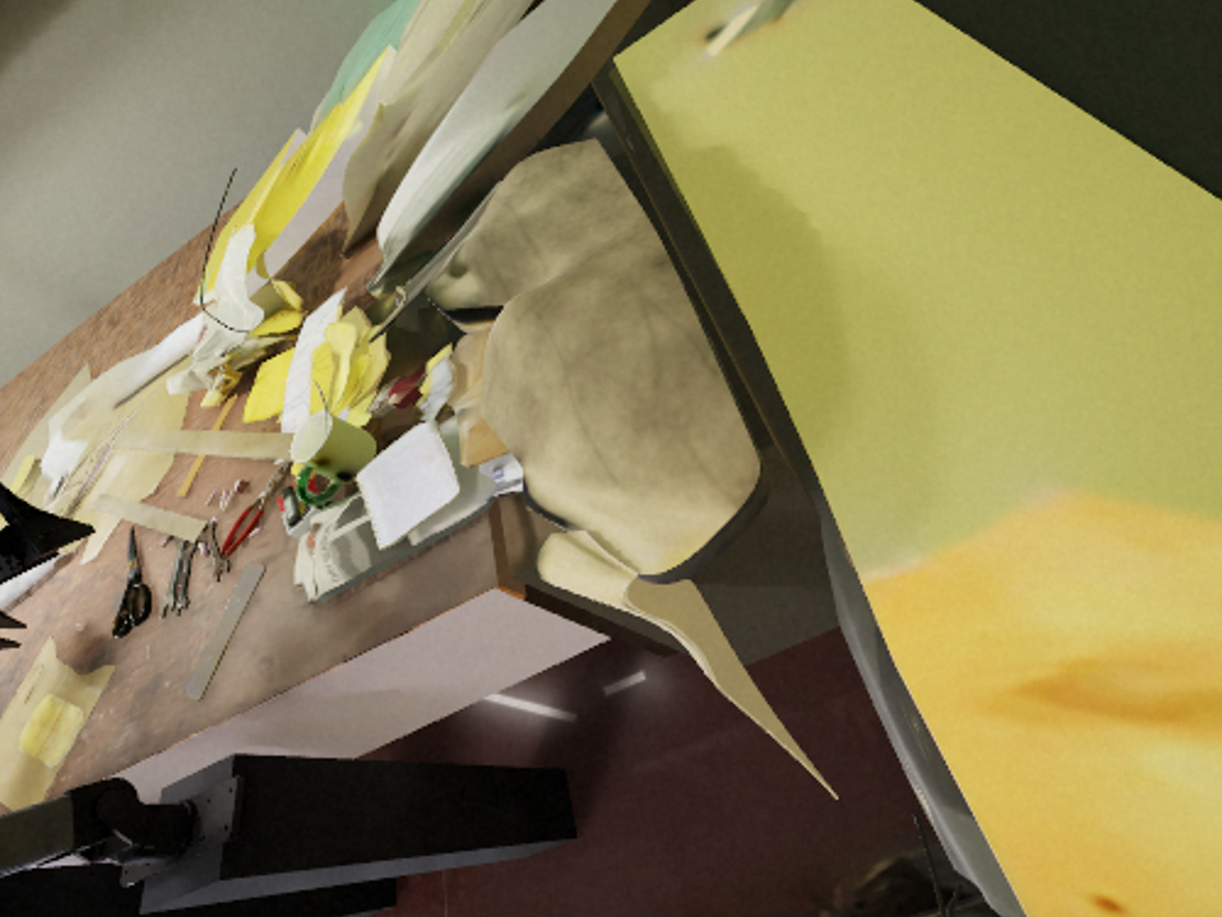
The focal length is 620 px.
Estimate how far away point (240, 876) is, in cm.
75.5
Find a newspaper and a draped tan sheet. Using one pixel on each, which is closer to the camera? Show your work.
Newspaper: at (343, 546), depth ≈ 88.0 cm
Draped tan sheet: at (636, 478), depth ≈ 66.5 cm
Compare the depths: 66.5 < 88.0
Answer: draped tan sheet
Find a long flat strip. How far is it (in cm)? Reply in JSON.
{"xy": [211, 443], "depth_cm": 122.5}
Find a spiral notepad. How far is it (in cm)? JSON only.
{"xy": [416, 495], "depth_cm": 85.4}
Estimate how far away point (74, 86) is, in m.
1.81
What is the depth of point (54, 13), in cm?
167.8
